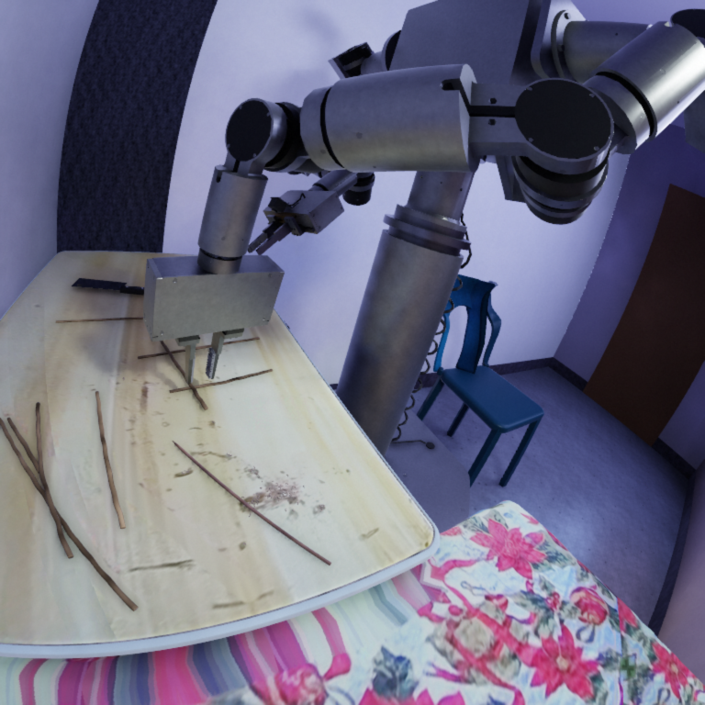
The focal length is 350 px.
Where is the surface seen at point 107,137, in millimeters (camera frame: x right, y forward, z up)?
(-671, 671, 590)

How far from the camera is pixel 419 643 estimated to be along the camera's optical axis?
252 millimetres

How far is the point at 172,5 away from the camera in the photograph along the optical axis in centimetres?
52.9

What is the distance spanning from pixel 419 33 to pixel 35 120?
2.632ft

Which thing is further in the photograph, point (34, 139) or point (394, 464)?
point (394, 464)

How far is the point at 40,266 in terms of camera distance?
0.63 m

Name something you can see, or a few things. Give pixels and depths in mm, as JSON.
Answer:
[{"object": "loose stick", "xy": [99, 415], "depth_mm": 342}, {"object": "cleaver", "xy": [120, 285], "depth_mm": 646}]

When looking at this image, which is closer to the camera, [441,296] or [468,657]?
[468,657]

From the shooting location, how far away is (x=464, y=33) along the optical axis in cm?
37.7

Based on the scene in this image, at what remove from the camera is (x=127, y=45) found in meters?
0.54

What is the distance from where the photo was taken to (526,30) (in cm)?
29.7

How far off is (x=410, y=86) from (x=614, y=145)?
0.582 feet

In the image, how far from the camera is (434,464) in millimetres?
924

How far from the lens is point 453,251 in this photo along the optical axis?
1.884 ft

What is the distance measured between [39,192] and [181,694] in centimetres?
97.0

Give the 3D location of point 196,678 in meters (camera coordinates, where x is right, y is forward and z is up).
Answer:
(-0.126, 0.176, -0.263)

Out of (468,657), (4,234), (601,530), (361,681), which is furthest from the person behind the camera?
(601,530)

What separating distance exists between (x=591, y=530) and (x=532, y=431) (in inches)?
25.65
